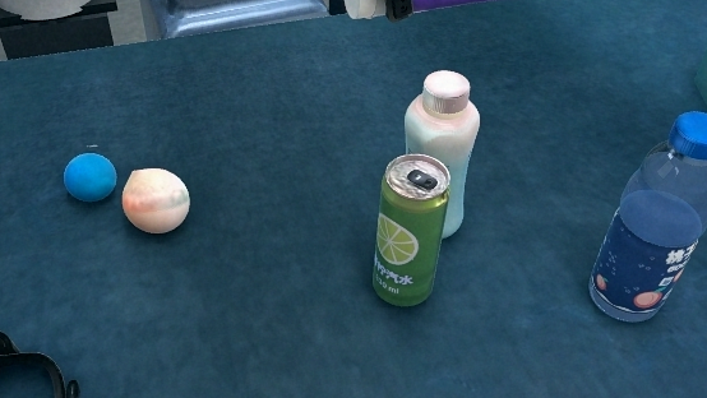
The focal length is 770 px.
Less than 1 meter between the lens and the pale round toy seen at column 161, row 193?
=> Yes
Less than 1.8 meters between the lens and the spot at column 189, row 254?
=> Yes
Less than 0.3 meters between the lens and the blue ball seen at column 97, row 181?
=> No
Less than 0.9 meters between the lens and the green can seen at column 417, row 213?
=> Yes
